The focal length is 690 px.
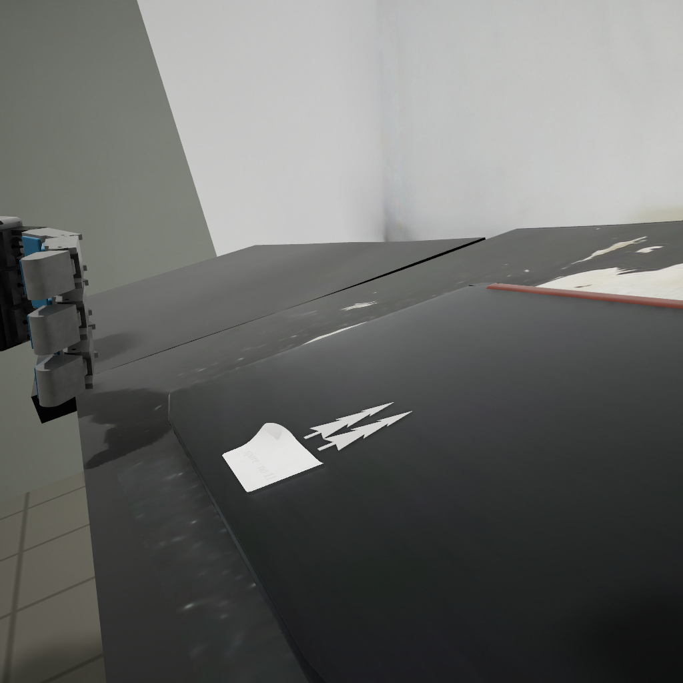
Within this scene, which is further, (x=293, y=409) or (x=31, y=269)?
(x=31, y=269)

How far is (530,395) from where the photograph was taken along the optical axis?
0.301m

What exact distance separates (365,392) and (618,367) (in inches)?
4.97

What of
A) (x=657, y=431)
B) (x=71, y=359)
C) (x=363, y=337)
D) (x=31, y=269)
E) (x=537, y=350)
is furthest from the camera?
(x=363, y=337)

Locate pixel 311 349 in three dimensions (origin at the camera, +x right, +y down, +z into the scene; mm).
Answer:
(-21, 5, 491)

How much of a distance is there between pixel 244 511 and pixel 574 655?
0.146m

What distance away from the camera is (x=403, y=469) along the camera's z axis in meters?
0.264

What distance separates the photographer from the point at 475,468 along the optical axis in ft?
0.818

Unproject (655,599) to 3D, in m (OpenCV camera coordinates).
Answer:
(0.074, 0.061, 0.162)

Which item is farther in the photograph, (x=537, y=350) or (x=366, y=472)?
(x=537, y=350)

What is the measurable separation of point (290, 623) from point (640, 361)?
19.7cm

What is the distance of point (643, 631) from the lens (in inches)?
6.07

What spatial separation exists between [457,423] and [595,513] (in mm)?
95

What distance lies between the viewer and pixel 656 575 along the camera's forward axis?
17.0 centimetres

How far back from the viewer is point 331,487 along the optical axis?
10.50 inches

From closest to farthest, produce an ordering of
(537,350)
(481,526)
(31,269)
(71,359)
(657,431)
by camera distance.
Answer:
1. (481,526)
2. (657,431)
3. (537,350)
4. (31,269)
5. (71,359)

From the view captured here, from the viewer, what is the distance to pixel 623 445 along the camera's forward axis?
23.6cm

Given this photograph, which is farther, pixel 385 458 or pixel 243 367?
pixel 243 367

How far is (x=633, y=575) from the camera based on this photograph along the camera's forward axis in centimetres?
17.2

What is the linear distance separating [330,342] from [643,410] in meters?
0.267

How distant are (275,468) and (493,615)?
14.4 centimetres

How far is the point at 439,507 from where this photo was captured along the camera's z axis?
23.0cm

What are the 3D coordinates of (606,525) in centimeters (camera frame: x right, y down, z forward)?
(7.5, 5.2, 19.5)
